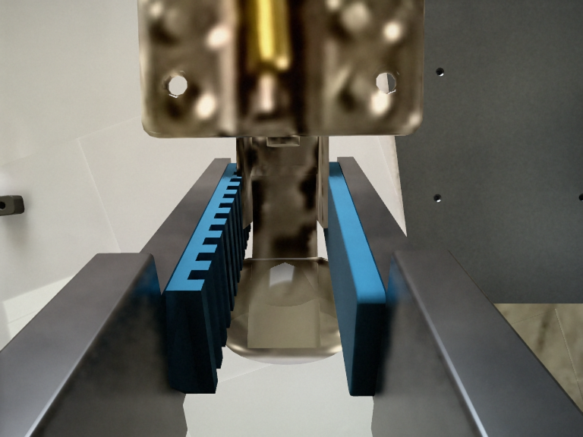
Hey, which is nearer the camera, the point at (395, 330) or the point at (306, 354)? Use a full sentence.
Between the point at (395, 330) and the point at (306, 354), the lens is nearest to the point at (395, 330).
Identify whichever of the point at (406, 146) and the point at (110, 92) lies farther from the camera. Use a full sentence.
Checking the point at (406, 146) against the point at (110, 92), the farther from the camera turns out to be the point at (406, 146).
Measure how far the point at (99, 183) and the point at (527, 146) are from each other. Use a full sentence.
The distance of the point at (99, 183) from the point at (527, 146) is about 24.6 in.
